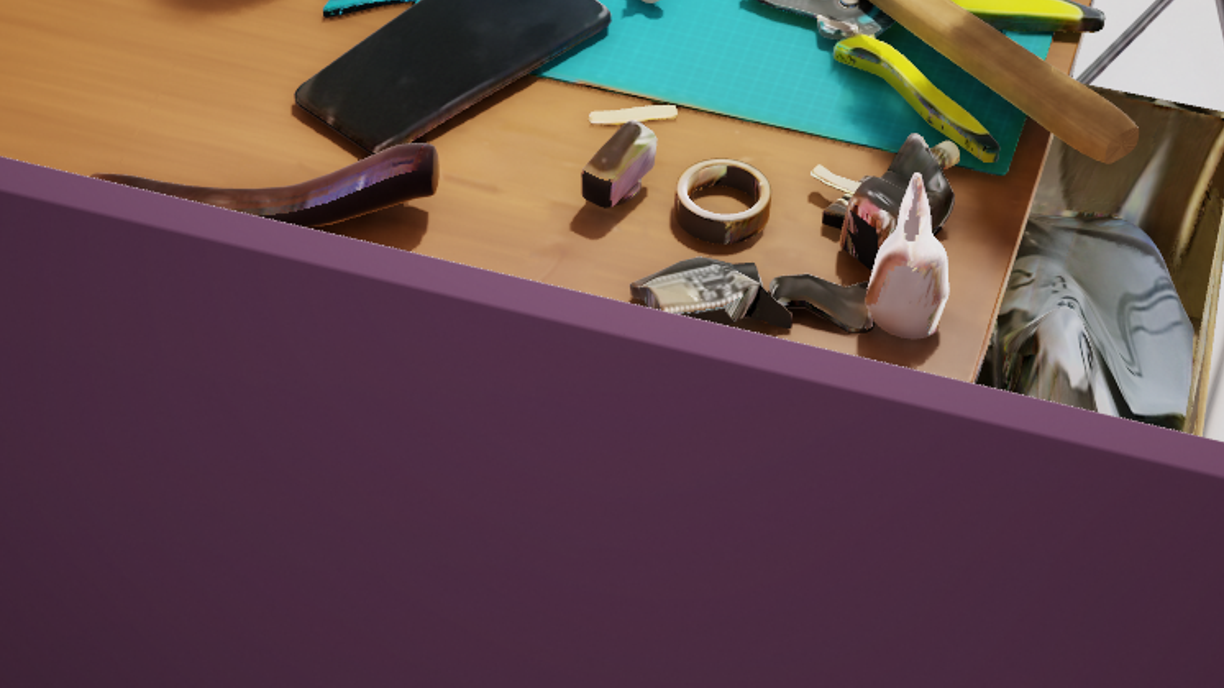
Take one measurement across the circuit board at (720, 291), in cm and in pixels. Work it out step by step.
Physical size ≈ 6.4 cm
Edge pixels: (635, 281), (772, 298)
Size in pixels = sqrt((772 - 635)^2 + (298 - 281)^2) = 138 px
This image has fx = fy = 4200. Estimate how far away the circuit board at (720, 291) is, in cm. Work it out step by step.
Distance = focal length * physical size / size in pixels = 4200 * 6.4 / 138 = 194.8 cm
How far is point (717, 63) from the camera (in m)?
2.05
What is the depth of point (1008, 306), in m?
2.18
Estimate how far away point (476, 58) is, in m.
2.03
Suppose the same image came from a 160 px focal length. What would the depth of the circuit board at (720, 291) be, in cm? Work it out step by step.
Distance = focal length * physical size / size in pixels = 160 * 6.4 / 138 = 7.4 cm
